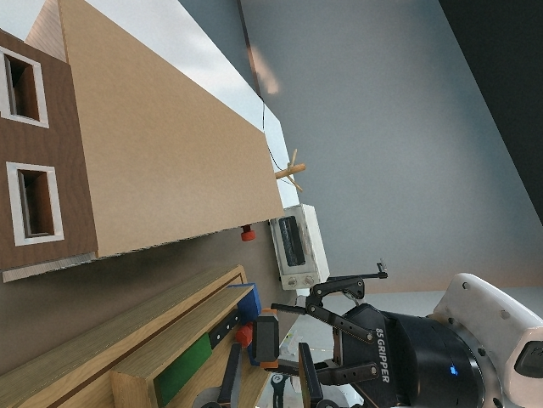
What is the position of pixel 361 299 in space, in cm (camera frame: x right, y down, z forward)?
(10.1, 10.8, 20.5)

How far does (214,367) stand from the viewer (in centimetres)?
29.4

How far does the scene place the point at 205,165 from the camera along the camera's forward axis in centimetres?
24.7

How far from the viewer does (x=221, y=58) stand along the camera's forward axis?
90.7 centimetres

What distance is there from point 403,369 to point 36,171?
0.316 meters

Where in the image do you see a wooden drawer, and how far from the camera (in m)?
(81,346), 0.231 m

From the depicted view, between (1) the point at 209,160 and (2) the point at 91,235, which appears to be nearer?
(2) the point at 91,235

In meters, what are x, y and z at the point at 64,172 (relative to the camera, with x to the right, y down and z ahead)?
(-0.139, -0.021, 0.121)

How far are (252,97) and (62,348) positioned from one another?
1282 millimetres

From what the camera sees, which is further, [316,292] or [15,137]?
[316,292]

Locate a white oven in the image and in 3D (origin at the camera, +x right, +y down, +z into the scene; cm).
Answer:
(305, 258), at (15.1, 24.0, 79.2)

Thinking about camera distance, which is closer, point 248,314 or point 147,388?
point 147,388

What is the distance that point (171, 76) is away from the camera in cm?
23.3

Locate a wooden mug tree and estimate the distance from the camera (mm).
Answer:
[280,173], 616 mm

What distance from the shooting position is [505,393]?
0.451 feet

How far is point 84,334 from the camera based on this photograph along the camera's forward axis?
0.268 m

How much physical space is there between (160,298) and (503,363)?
445mm

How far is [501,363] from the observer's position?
0.139m

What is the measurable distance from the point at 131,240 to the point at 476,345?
0.309m

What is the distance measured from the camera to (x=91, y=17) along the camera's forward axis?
16.2 centimetres
